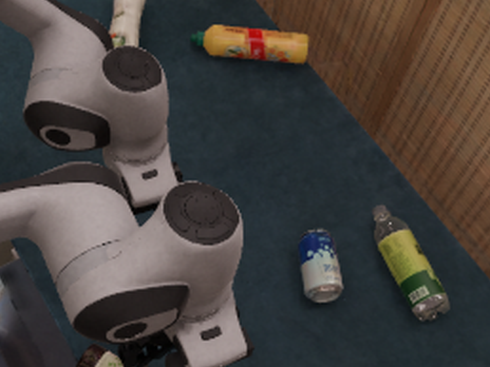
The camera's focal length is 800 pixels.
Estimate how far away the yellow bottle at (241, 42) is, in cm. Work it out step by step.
Actual size ≈ 20.9 cm
Endpoints: (203, 39), (307, 49)
Size in the image = √((307 − 203)² + (49 − 39)²) = 104 px
Depth = focal length × actual size ÷ size in the image = 800 × 20.9 ÷ 104 = 160.8 cm
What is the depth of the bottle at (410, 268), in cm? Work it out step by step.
Actual size ≈ 22.3 cm
Endpoints: (377, 205), (436, 316)
Size in the image = √((436 − 377)² + (316 − 205)²) = 126 px
Depth = focal length × actual size ÷ size in the image = 800 × 22.3 ÷ 126 = 141.6 cm
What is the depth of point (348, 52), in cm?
201.6
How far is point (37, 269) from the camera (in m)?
1.40
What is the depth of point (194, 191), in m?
0.71
